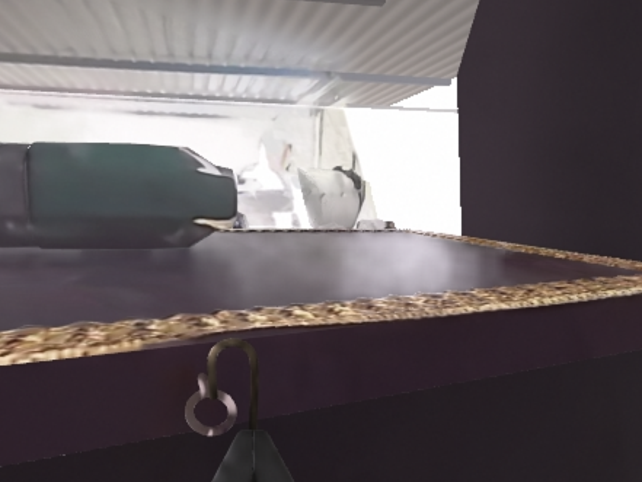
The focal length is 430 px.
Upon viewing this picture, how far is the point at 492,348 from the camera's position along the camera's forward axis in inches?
6.13

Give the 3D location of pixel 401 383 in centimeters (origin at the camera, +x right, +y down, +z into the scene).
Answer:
(2.5, 4.5, 13.8)

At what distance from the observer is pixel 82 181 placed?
0.238 m

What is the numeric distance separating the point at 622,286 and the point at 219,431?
0.185 meters

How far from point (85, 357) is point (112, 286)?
78 mm

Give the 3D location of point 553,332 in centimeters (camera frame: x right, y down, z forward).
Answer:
(8.4, 3.4, 16.9)

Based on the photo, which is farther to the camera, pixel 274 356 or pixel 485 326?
pixel 485 326

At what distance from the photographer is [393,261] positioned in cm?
25.9

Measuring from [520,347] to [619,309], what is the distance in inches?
2.09

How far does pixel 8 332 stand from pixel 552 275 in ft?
0.756

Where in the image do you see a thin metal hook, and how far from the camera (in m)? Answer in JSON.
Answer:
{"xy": [254, 379], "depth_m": 0.098}

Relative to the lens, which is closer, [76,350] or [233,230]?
[76,350]

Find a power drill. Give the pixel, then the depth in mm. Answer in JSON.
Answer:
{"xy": [24, 187], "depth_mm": 230}

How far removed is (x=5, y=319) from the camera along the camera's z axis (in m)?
0.116

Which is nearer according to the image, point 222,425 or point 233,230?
point 222,425

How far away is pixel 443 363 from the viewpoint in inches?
5.74

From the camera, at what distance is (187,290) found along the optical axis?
163 mm

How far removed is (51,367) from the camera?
0.294ft

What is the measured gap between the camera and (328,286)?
0.182 m
